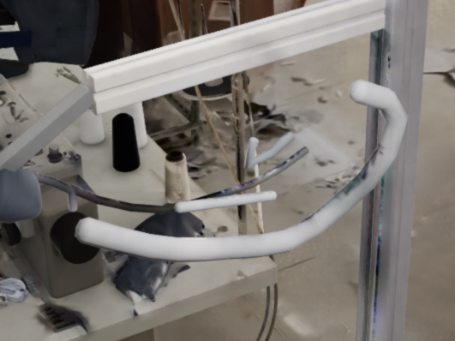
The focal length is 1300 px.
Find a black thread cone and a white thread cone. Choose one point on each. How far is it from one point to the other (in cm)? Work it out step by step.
Black thread cone: pixel (125, 140), depth ≈ 254.1 cm
White thread cone: pixel (174, 183), depth ≈ 242.8 cm
Gap across the image ≈ 13.2 cm
Depth gap = 254.1 - 242.8 = 11.3 cm
Distance = sqrt(gap across the image^2 + depth gap^2) = sqrt(13.2^2 + 11.3^2) = 17.4 cm
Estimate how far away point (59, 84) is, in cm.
289.7
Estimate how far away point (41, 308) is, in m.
2.204
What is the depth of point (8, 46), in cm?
214.2
